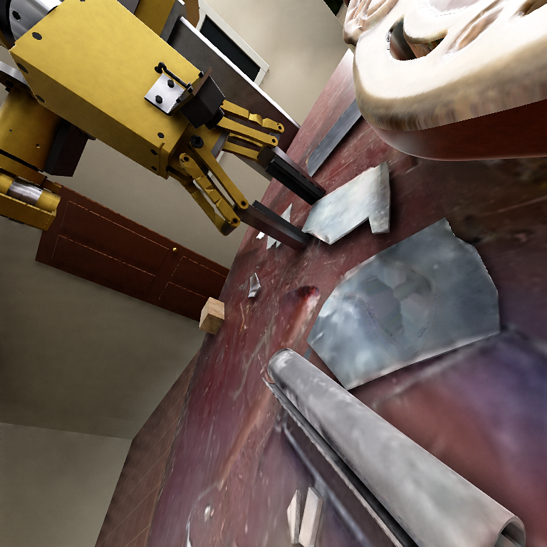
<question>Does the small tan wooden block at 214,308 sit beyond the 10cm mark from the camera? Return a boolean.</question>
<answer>true</answer>
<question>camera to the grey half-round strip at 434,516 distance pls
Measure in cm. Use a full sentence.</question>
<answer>The grey half-round strip at 434,516 has a depth from the camera of 5cm.</answer>
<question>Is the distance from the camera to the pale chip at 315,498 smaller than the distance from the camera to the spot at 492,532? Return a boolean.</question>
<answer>false</answer>
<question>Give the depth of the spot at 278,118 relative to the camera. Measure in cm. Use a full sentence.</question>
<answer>The estimated depth of the spot at 278,118 from the camera is 55cm.</answer>
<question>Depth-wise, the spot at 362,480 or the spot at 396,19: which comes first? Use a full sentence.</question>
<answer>Comparing the spot at 362,480 with the spot at 396,19, the nearer to the camera is the spot at 362,480.</answer>
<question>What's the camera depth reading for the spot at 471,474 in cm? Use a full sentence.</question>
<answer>The distance from the camera to the spot at 471,474 is 7cm.</answer>
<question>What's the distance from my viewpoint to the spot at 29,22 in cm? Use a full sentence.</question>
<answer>In this image, the depth of the spot at 29,22 is roughly 13cm.</answer>
